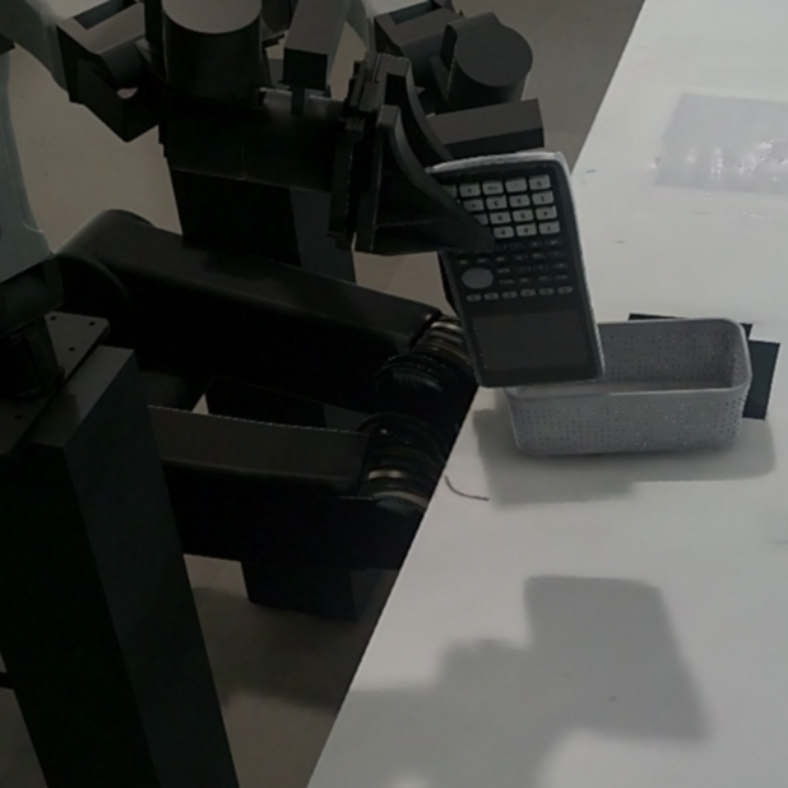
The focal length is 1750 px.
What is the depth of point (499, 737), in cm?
112.9
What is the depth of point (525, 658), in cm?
118.0
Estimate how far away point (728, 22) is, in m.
1.850
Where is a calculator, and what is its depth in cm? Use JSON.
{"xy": [520, 305], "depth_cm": 113.9}
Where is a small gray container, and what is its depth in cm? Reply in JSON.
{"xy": [672, 403], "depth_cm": 129.3}
